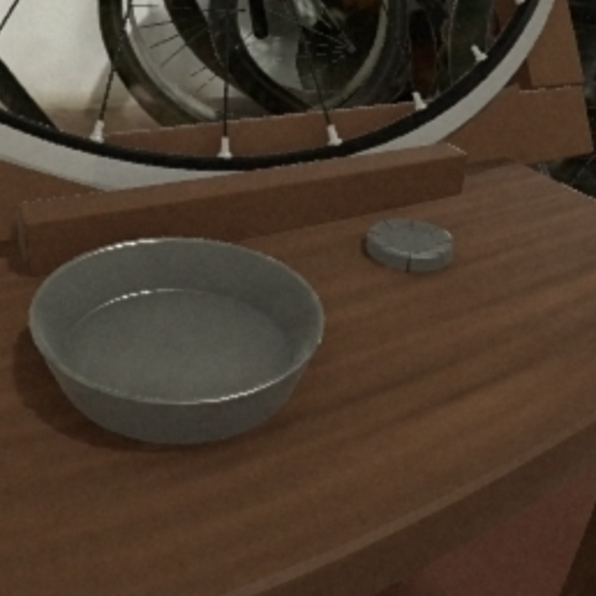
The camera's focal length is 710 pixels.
Input: Which of these two is further from the camera: the surface at (176, 382), the round light grey disc @ (389, 241)? Use a full sentence.
Output: From the camera's viewpoint, the farther of the surface at (176, 382) and the round light grey disc @ (389, 241) is the round light grey disc @ (389, 241).
Input: Which of these two is further from the camera: the round grey container @ (239, 326), the surface at (377, 139)? Use a full sentence.
Output: From the camera's viewpoint, the farther of the round grey container @ (239, 326) and the surface at (377, 139) is the surface at (377, 139).
Input: Which of these two is further from the camera: the surface at (185, 423), the surface at (384, 51)? Use a full sentence.
Output: From the camera's viewpoint, the farther of the surface at (185, 423) and the surface at (384, 51) is the surface at (384, 51).
Input: Which of these two is further from the camera: the surface at (414, 35), the surface at (280, 322)? Use a full sentence.
Output: From the camera's viewpoint, the farther of the surface at (414, 35) and the surface at (280, 322) is the surface at (414, 35).
Input: What is the Euclidean distance between the round light grey disc @ (389, 241) and the round grey container @ (239, 326)? Roughly is fine. Use a full sentence.
Output: The straight-line distance between the round light grey disc @ (389, 241) and the round grey container @ (239, 326) is 0.10 meters.
Input: What's the camera depth reading for the surface at (153, 343)? Roughly is fine. Use a full sentence.
Output: The estimated depth of the surface at (153, 343) from the camera is 0.25 meters.
Input: If I drew a straight line from the surface at (153, 343) to the surface at (280, 322), how long would it be? Roughly is fine. Use a full sentence.
Output: The surface at (280, 322) lies at a distance from the surface at (153, 343) of about 0.05 meters.
